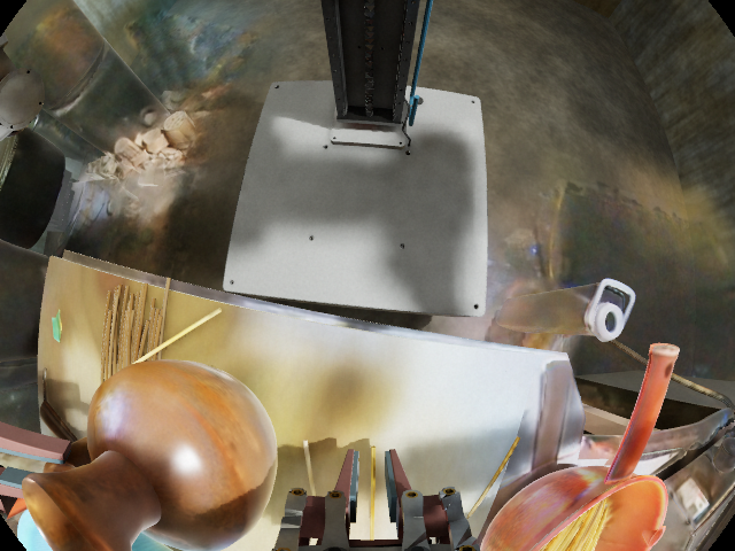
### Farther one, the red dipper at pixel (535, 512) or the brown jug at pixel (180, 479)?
The red dipper

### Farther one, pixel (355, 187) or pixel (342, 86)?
Pixel (355, 187)

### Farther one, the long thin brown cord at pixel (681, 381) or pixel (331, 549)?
The long thin brown cord at pixel (681, 381)

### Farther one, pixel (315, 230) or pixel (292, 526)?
Pixel (315, 230)

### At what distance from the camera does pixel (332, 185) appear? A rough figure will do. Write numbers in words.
Sixty-three centimetres

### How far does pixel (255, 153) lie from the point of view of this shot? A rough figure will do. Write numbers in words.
Sixty-four centimetres

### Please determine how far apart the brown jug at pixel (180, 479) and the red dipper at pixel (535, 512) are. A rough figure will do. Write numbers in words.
Twenty-five centimetres

